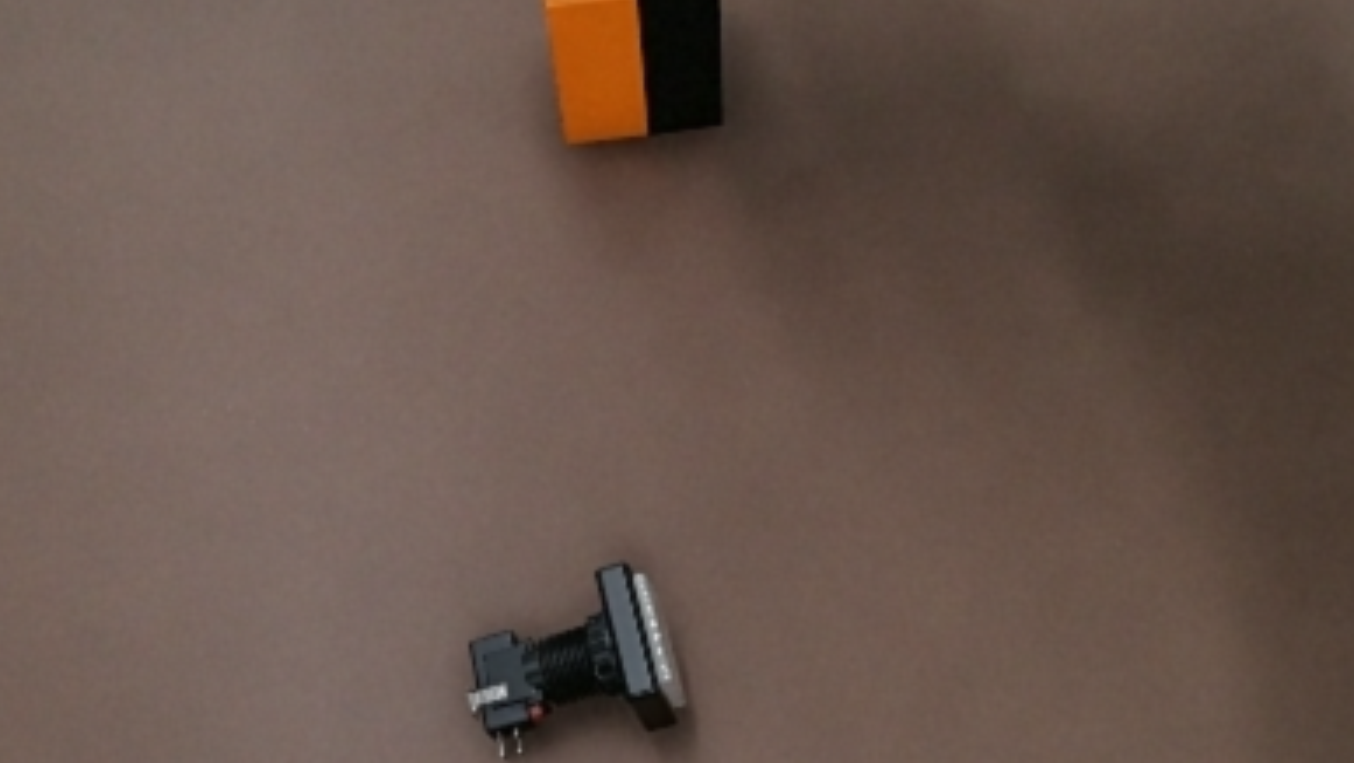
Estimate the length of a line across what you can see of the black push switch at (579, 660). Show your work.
True size ≈ 6.8 cm
Endpoints: (469, 688), (667, 638)
Size in pixels = √((667 - 469)² + (688 - 638)²) = 204 px
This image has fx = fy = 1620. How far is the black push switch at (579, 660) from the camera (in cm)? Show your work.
Distance from the camera = focal length · true size / size in pixels = 1620 · 6.8 / 204 = 54.0 cm
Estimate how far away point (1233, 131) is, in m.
0.618
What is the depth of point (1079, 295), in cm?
59.1
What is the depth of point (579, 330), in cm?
60.9
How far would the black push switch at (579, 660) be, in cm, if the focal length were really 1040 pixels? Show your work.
Distance from the camera = focal length · true size / size in pixels = 1040 · 6.8 / 204 = 34.7 cm
